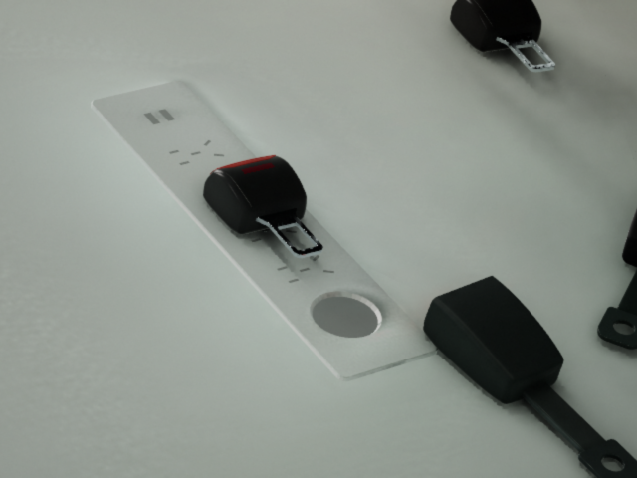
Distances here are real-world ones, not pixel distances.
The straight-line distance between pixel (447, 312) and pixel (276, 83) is 0.3 m.
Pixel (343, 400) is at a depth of 1.5 m.
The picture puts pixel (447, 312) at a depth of 1.6 m.
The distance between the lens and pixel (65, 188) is 1.7 m.
